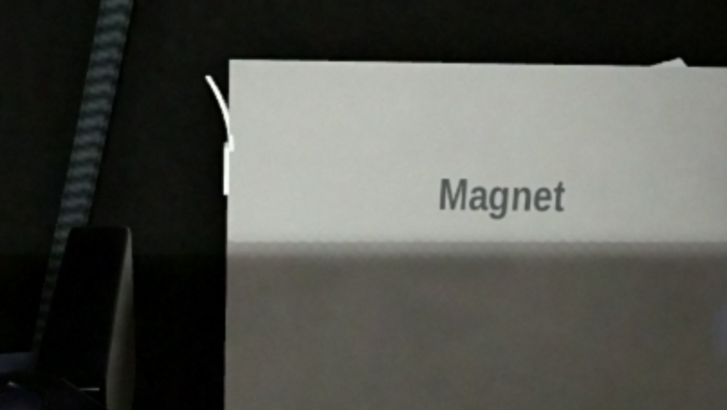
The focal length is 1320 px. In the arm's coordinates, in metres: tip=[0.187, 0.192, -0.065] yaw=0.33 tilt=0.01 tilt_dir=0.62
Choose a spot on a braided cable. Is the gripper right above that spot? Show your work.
Braided cable: at (71, 203)
Spot straight below the gripper: (441, 180)
Offset right in the picture ≈ -0.055 m
Offset up in the picture ≈ -0.007 m
Picture right, in the arm's axes = (cos(yaw), sin(yaw)) = (cos(0.33), sin(0.33)) = (0.946, 0.324)
Picture up, in the arm's axes = (-sin(yaw), cos(yaw)) = (-0.324, 0.946)
Move = offset right × picture right + offset up × picture up = -0.055 × (0.946, 0.324) + (-0.007) × (-0.324, 0.946) = (-0.050, -0.024) m
Goal = tip + move = (0.187, 0.192) + (-0.050, -0.024) = (0.137, 0.168) m
Distance to move = √((-0.050)² + (-0.024)²) = 0.055 m
Lined up (within 0.02 m)? 0.055 ≥ 0.02, so no
